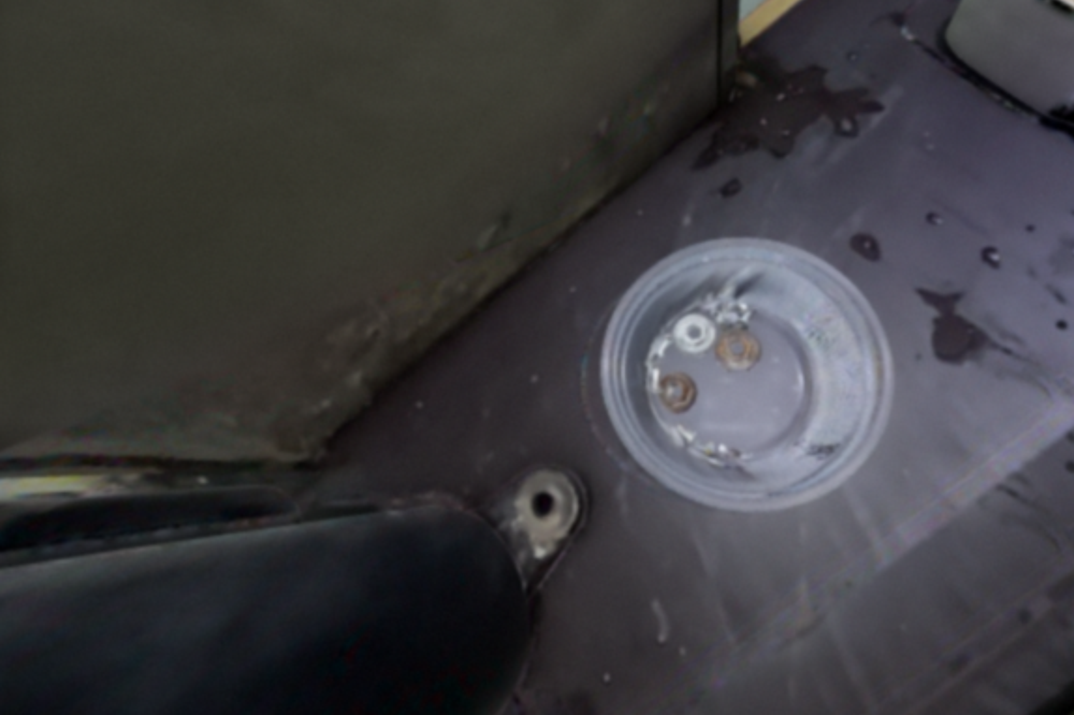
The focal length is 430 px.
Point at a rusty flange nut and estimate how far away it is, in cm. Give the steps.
Location: (732, 337)
Endpoints: (715, 350), (761, 350)
Size in pixels = 761 - 715 = 46 px
Real size: about 2.1 cm
Depth = focal length * real size / size in pixels = 430 * 2.1 / 46 = 19.6 cm
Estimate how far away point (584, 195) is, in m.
0.240
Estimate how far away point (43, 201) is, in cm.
10.8
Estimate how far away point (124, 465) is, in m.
0.183
